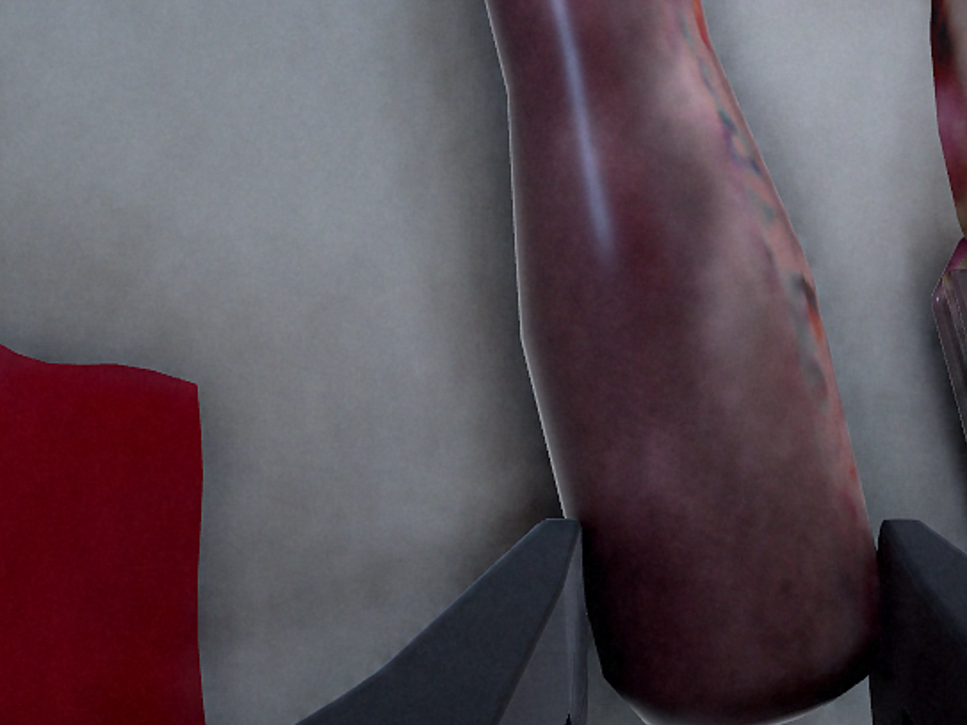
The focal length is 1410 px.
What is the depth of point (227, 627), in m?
0.106
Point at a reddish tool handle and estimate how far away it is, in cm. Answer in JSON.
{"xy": [682, 191], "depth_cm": 9.4}
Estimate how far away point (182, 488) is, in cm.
8.3
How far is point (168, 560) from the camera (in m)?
0.082
